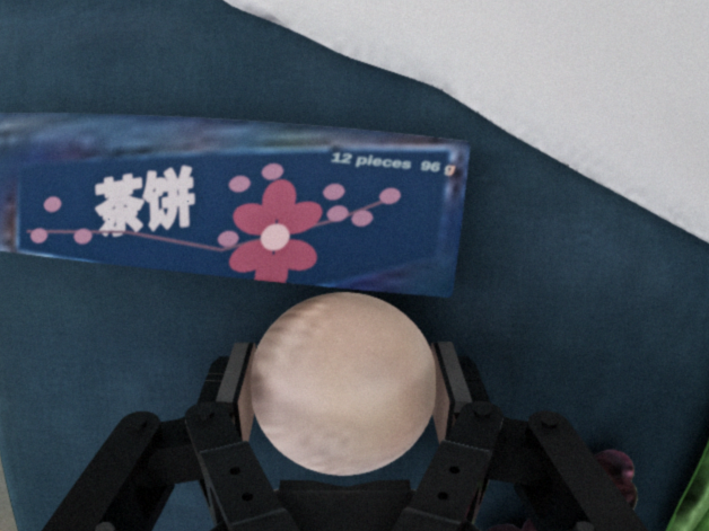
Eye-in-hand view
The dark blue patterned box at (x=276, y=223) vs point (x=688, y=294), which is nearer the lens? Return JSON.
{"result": "dark blue patterned box at (x=276, y=223)"}
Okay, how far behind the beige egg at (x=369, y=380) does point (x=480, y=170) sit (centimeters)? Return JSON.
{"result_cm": 3.8}
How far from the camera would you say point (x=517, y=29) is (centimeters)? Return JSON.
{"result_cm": 18.2}
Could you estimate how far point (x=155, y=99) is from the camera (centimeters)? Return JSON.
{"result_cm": 18.8}
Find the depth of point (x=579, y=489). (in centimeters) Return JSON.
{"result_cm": 11.7}
